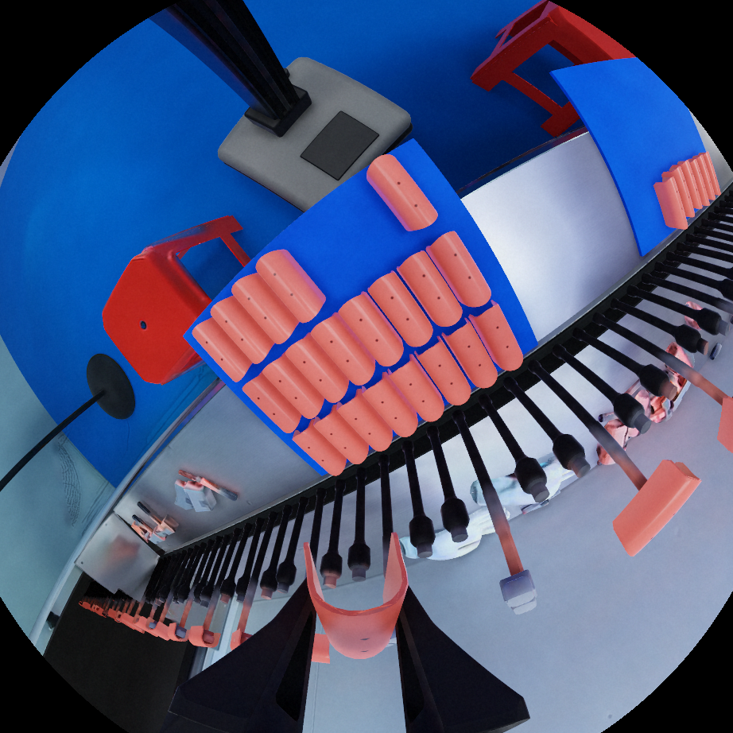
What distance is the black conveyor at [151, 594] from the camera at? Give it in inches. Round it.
18
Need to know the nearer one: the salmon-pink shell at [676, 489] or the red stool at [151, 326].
salmon-pink shell
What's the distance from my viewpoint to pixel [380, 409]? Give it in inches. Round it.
12
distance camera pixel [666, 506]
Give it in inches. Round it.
4
